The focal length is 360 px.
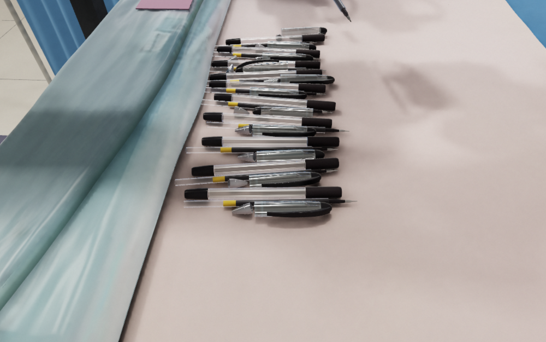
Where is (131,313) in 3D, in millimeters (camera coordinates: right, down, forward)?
(-91, 91, 233)

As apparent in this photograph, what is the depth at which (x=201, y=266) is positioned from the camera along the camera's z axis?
255 mm

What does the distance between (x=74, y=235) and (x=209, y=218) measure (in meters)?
0.093

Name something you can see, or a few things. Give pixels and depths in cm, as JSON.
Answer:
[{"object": "clear pen barrel", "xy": [242, 97], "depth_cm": 37.1}, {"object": "pen cap", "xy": [243, 67], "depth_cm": 40.6}]

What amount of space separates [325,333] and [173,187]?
0.539 feet

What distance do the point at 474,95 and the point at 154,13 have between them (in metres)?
0.373

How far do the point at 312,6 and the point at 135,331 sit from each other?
487mm

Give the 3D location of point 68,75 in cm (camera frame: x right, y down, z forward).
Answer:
(-19.3, -9.0, 34.3)

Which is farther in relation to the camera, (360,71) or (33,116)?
(360,71)

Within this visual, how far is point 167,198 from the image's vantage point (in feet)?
0.969

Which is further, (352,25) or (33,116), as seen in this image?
(352,25)

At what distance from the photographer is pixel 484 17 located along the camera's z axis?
20.11 inches

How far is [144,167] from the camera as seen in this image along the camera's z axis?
0.284m

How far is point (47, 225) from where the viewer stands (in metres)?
0.229

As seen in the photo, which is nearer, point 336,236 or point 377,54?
point 336,236

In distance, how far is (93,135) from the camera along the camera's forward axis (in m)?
0.284

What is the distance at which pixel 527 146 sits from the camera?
0.335m

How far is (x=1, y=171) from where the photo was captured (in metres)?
0.260
